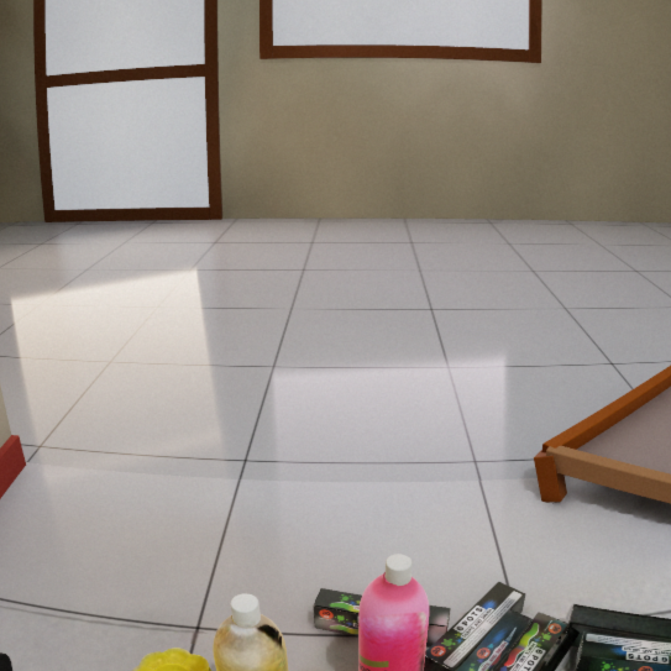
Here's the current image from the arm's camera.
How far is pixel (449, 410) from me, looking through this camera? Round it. 1.3 meters.
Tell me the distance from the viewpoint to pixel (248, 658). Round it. Somewhere near 0.5 meters.
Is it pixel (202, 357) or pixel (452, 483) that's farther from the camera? Pixel (202, 357), I'd say.
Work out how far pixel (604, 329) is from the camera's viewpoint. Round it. 1.7 meters from the camera.
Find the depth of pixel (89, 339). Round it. About 1.7 meters.
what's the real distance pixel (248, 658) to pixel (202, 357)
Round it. Looks like 1.1 meters.
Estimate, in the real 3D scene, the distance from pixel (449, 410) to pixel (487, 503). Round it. It's about 0.3 meters.
